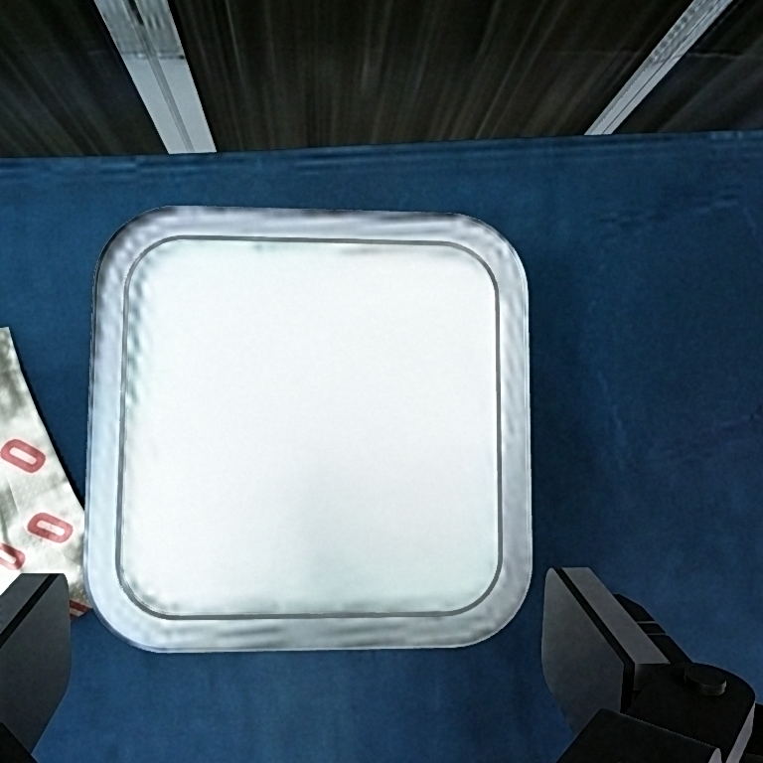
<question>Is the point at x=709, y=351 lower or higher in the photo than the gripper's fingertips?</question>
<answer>Higher</answer>
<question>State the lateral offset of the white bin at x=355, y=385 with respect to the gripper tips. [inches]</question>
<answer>0.5 inches to the right</answer>
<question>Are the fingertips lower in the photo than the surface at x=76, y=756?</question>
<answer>No</answer>
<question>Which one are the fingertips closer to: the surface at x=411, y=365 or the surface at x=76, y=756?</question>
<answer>The surface at x=411, y=365</answer>
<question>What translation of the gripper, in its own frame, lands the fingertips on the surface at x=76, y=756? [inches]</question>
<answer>4.7 inches to the left, 7.1 inches down, 9.0 inches forward</answer>
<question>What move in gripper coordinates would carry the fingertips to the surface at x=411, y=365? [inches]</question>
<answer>1.2 inches to the right, 1.2 inches up, 4.3 inches forward</answer>
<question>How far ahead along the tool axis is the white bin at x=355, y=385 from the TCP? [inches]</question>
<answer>Around 4.2 inches</answer>
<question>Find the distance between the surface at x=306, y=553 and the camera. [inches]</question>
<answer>Around 9.7 inches</answer>
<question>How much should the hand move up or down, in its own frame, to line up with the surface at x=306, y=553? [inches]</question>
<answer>1.0 inches down</answer>
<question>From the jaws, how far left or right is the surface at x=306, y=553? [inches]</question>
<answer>0.1 inches to the left</answer>
